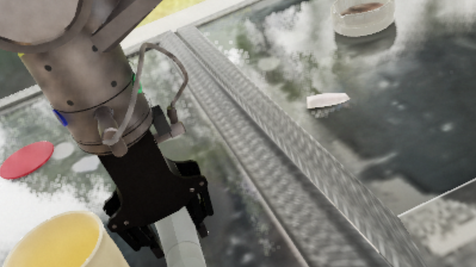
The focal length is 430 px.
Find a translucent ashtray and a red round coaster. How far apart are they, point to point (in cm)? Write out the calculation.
Translucent ashtray: at (371, 17), depth ≈ 67.2 cm
Red round coaster: at (31, 153), depth ≈ 69.1 cm
Offset in the image plane ≈ 58.2 cm
Depth offset = 69.1 - 67.2 = 1.9 cm
Total distance = sqrt(offset in the image plane^2 + depth offset^2) = sqrt(58.2^2 + 1.9^2) = 58.2 cm
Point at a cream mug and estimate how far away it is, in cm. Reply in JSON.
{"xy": [54, 255], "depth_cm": 42.2}
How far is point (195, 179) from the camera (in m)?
0.36
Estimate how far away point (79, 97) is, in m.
0.26
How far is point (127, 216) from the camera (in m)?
0.35
